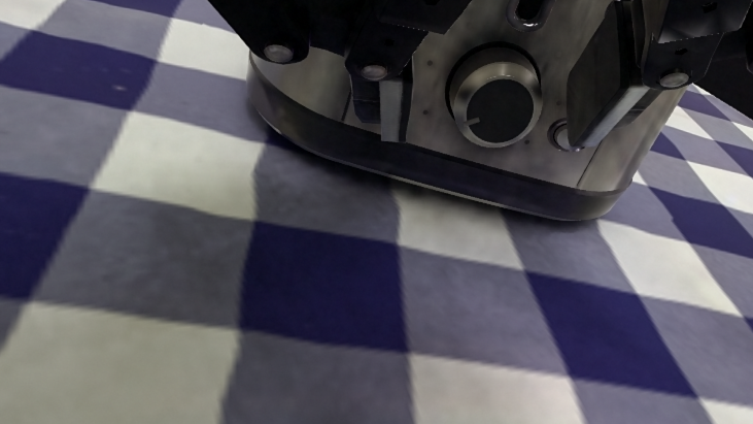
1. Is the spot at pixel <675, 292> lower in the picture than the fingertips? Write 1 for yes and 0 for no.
1.
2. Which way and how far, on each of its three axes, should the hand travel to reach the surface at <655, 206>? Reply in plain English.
My fingers reach the surface at <655, 206> once I move 9.0 centimeters right, 0.1 centimeters down and 8.7 centimeters forward.
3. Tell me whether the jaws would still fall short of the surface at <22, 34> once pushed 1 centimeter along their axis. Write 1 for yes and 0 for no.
1
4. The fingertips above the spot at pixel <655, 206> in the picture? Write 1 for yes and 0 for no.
1.
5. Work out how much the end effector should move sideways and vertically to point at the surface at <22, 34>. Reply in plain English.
The sideways and vertical offset from the gripper's axis to the surface at <22, 34> is 15.3 centimeters left and 4.1 centimeters up.
